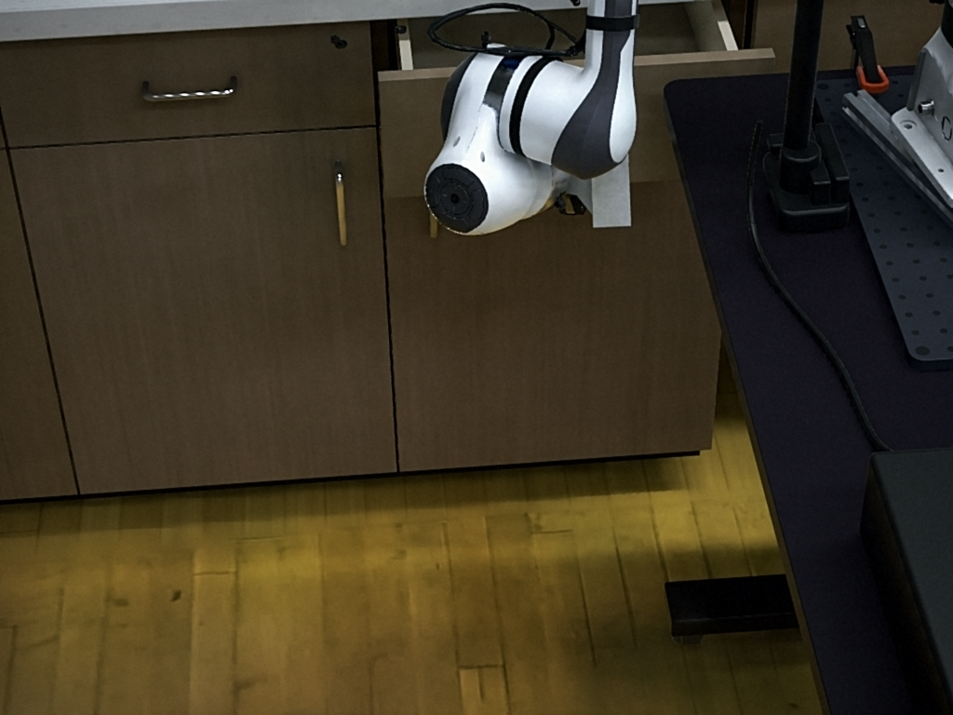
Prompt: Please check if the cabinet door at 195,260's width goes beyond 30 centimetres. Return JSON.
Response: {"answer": true}

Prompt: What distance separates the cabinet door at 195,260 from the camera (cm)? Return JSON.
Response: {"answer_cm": 244}

